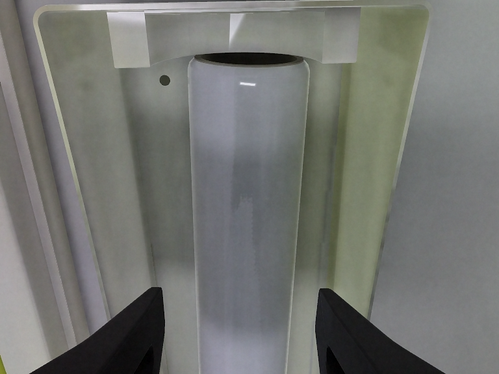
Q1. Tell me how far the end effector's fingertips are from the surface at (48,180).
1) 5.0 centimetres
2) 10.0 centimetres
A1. 2) 10.0 centimetres

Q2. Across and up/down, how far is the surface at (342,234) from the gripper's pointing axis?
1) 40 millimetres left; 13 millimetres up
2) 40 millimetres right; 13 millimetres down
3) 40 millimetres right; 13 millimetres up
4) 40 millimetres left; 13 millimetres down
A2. 2) 40 millimetres right; 13 millimetres down

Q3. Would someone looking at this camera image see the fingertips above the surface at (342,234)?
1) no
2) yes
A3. 1) no

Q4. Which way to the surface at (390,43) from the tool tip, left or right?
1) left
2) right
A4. 2) right

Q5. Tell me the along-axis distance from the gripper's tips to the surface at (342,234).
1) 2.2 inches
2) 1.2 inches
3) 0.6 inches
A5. 1) 2.2 inches

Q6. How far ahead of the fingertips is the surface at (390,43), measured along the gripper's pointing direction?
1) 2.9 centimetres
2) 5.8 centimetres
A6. 1) 2.9 centimetres

